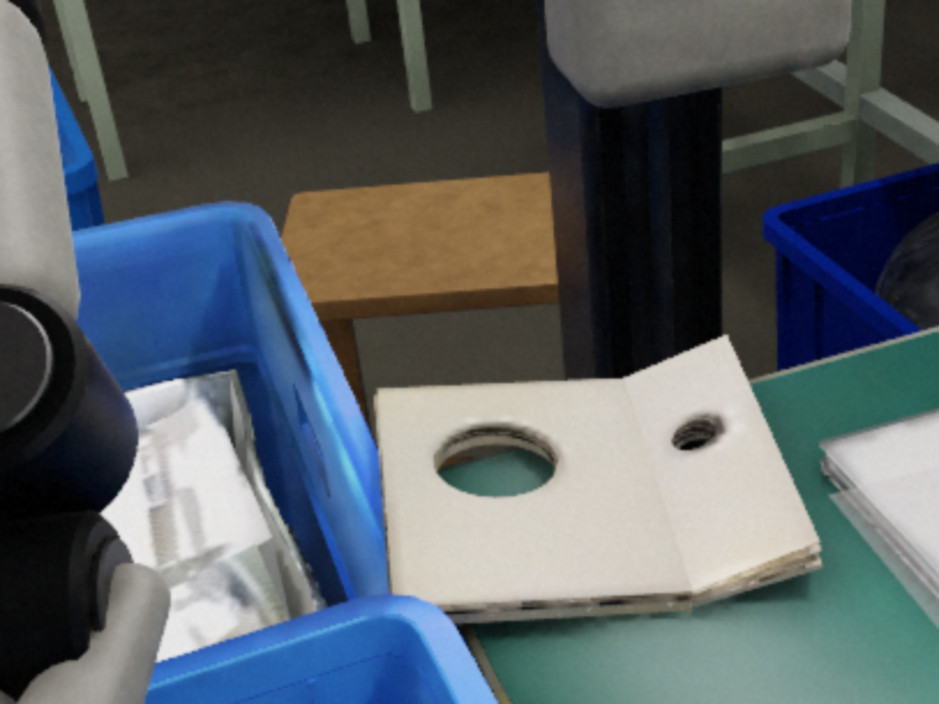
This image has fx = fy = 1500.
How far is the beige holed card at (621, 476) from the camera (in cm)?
63.5
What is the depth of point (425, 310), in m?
1.430
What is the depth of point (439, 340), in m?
2.281
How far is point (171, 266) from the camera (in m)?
0.922
